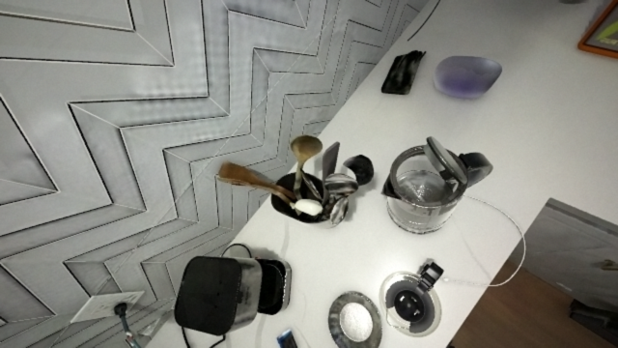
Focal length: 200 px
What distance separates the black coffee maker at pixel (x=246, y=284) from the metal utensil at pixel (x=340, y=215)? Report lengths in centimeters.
25.1 cm.
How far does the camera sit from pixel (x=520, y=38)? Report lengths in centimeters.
65.3 cm.
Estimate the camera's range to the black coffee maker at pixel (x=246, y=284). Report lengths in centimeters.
43.9 cm.
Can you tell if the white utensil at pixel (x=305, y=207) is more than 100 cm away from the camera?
No.
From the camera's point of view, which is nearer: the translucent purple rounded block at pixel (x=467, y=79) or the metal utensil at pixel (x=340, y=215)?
The metal utensil.
